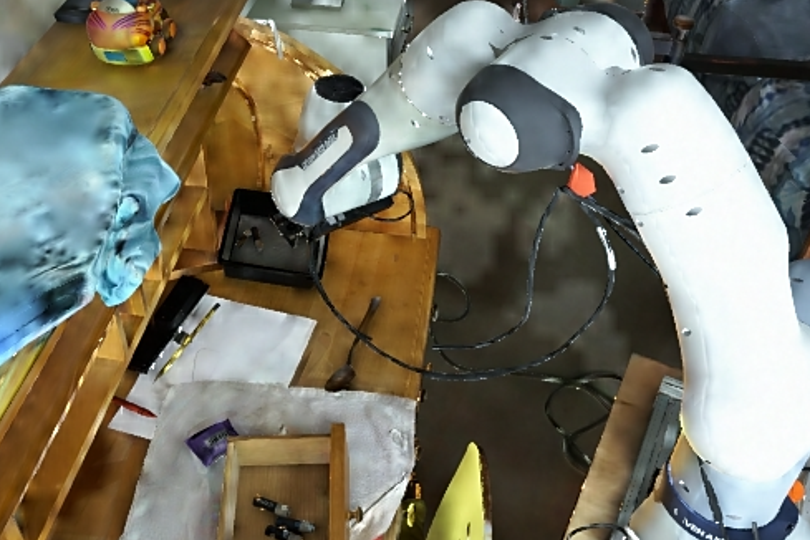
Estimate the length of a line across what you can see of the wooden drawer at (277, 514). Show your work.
True span ≈ 17.3 cm
Edge pixels: (218, 512), (362, 518)
Apparent span = √((362 - 218)² + (518 - 512)²) = 144 px
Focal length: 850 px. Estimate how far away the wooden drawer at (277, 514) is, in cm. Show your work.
Depth = focal length · true span / apparent span = 850 · 17.3 / 144 = 102.1 cm
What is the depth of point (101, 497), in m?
1.112
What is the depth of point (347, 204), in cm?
111.5
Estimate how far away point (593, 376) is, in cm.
218.2
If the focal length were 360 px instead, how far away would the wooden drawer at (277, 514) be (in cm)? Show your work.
Depth = focal length · true span / apparent span = 360 · 17.3 / 144 = 43.2 cm
